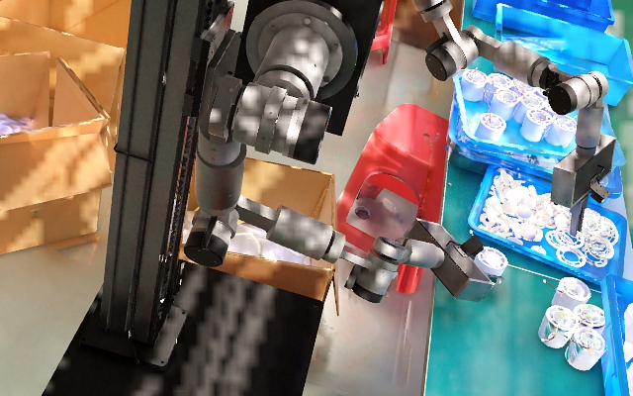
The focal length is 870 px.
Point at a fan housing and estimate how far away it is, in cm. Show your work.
Position in the image: (587, 342)
Endpoints: (579, 327), (591, 368)
Size in the image = √((591 − 579)² + (368 − 327)²) = 43 px
Real size ≈ 7.2 cm
Distance = focal length × real size ÷ size in the image = 870 × 7.2 ÷ 43 = 145.7 cm
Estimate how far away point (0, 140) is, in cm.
214.2
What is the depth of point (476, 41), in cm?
168.9
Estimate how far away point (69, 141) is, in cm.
224.5
